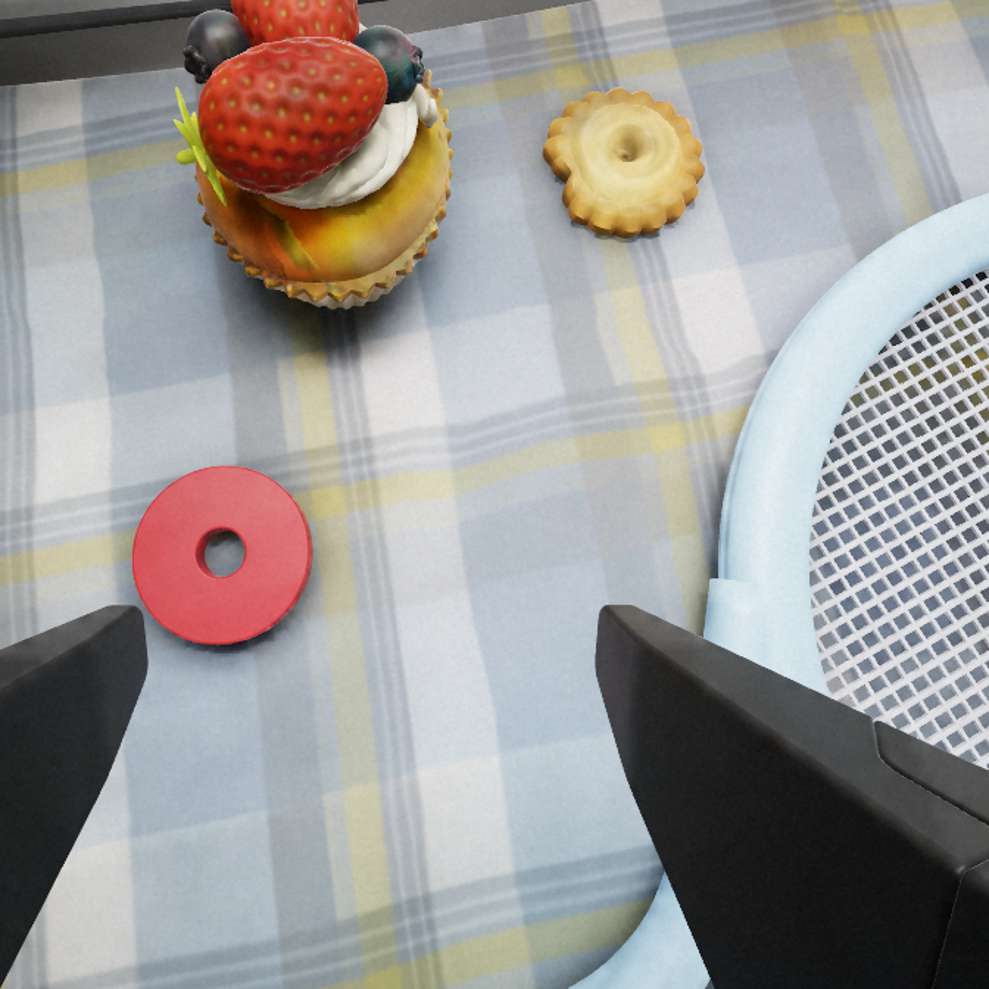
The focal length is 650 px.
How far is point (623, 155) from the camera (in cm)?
18.7
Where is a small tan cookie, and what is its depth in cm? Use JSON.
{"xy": [630, 186], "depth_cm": 18.0}
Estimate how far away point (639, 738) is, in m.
0.073
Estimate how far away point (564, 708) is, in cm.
16.2
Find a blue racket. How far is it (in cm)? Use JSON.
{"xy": [767, 511], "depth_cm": 15.3}
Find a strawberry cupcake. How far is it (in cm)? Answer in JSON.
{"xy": [343, 127], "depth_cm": 12.2}
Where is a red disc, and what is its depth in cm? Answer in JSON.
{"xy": [171, 555], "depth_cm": 16.1}
